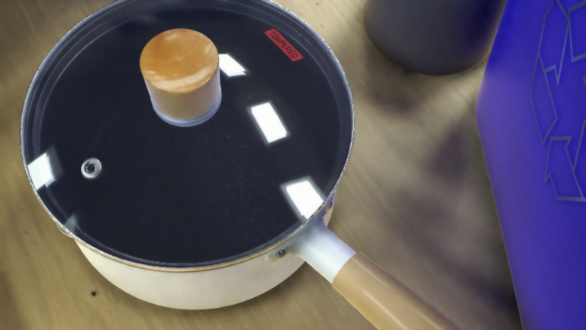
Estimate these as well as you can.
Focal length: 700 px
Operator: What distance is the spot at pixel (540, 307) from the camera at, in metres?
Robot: 0.355 metres
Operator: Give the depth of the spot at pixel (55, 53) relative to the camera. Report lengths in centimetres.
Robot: 37.6 centimetres
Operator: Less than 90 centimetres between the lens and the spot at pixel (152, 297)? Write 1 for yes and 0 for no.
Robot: 1
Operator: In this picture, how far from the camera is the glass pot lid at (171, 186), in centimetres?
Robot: 32.9 centimetres
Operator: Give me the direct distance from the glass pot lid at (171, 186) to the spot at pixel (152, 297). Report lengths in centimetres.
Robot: 8.1 centimetres
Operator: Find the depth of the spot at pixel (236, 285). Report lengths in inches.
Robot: 14.3 inches
